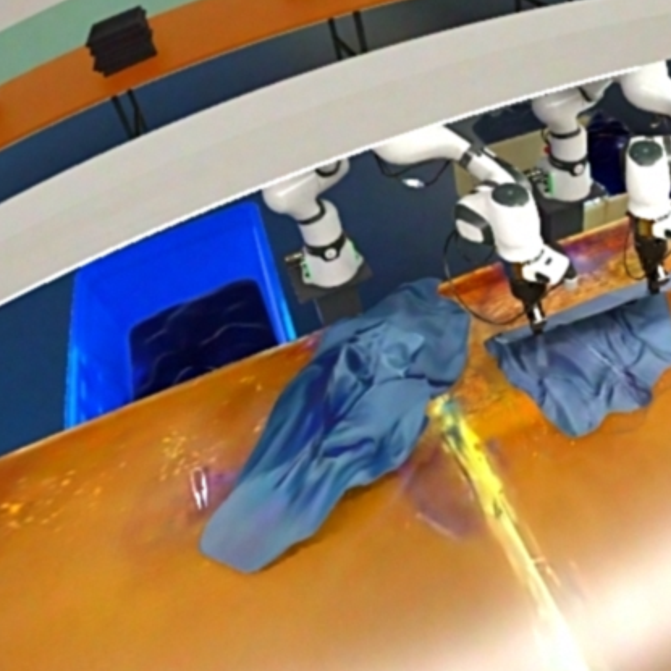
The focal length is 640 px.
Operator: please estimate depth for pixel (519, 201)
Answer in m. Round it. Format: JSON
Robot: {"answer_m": 1.1}
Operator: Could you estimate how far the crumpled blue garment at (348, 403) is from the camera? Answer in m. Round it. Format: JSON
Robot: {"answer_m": 1.5}
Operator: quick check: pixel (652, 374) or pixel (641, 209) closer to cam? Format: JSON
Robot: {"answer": "pixel (641, 209)"}
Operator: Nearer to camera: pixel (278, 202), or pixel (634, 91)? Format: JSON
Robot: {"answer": "pixel (634, 91)"}
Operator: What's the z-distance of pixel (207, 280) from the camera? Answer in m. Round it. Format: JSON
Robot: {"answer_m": 2.6}
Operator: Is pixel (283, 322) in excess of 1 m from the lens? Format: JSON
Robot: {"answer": true}
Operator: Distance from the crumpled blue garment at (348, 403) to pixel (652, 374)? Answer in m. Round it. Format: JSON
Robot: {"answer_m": 0.7}
